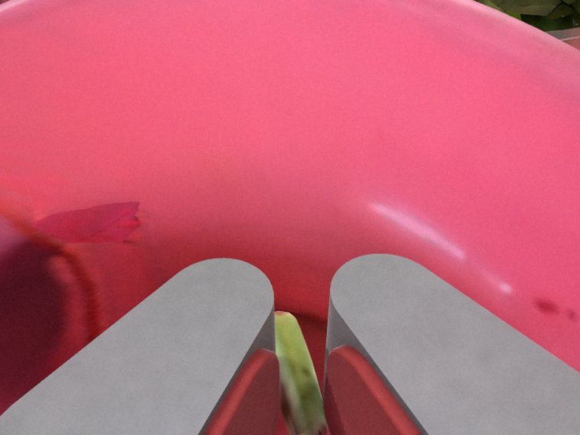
(1) Is it the spot at 8,214 or the spot at 385,277 that's farther from the camera?
Solution: The spot at 8,214
(2) Give the depth of the spot at 513,103 relative to the camera. (in inches) Round it.
Solution: 4 inches
(3) Tell me the distance from the camera to the spot at 63,310. (in inches) Round it.
Solution: 7 inches
(4) Let me know the depth of the spot at 435,351. (in inches) Round it.
Solution: 3 inches
(5) how far away is the spot at 324,10 from the spot at 63,310
(in inches) Round it.
Solution: 5 inches
